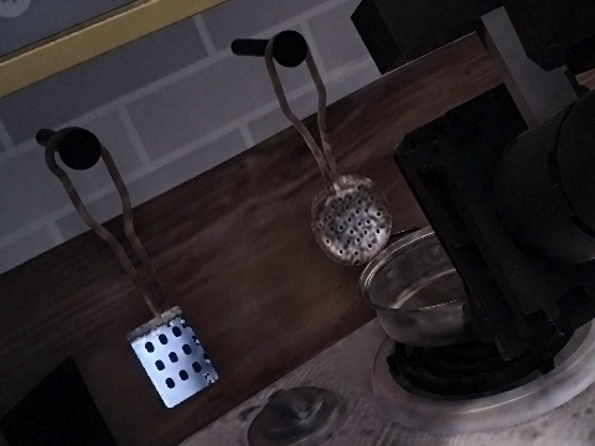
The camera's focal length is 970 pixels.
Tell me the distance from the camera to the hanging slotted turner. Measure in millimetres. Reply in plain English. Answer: From where the picture was taken, the hanging slotted turner is about 479 mm away.
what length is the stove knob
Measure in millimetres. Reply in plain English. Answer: The maximum extent of the stove knob is roughly 39 mm.
